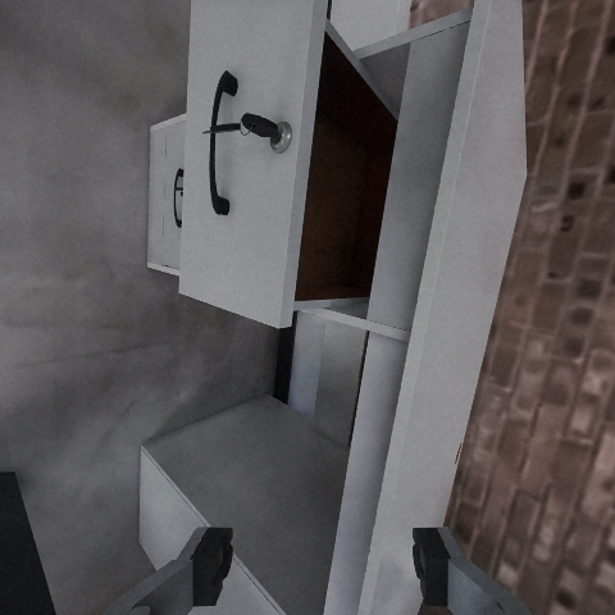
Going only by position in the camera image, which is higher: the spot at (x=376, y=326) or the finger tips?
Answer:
In the camera image, the spot at (x=376, y=326) appears higher than the finger tips.
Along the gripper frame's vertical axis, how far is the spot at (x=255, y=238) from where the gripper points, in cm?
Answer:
It's 16.1 centimeters up in the gripper's frame.
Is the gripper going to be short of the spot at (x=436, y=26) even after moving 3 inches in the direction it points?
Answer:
yes
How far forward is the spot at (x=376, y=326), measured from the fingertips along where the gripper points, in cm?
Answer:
21.5 centimeters in the pointing direction.
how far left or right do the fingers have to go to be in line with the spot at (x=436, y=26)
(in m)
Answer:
Something like 0.107 meters to the right.
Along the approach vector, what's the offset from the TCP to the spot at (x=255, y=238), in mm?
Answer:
120 millimeters or so.
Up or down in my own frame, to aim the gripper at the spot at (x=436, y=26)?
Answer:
Move the gripper up.
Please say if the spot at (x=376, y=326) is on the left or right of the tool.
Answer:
Looks like right.
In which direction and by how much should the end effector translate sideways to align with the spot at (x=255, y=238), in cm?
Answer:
Should be 6.4 centimeters to the left.
